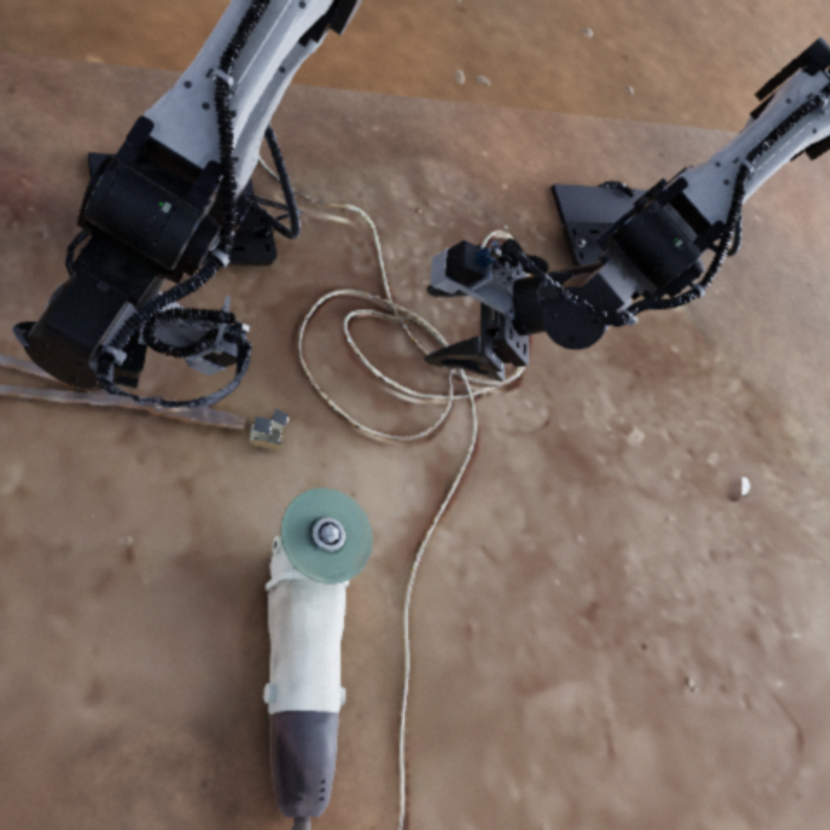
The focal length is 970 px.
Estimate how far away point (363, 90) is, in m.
1.254
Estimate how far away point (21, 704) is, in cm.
82.4
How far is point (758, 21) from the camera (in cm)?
170.8
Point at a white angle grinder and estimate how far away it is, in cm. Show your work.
Position in the image: (308, 676)
Endpoints: (278, 807), (332, 489)
Size in the image = sqrt((332 - 278)^2 + (807 - 489)^2) = 323 px
Physical size ≈ 28.6 cm
Depth = focal length * physical size / size in the image = 970 * 28.6 / 323 = 85.9 cm
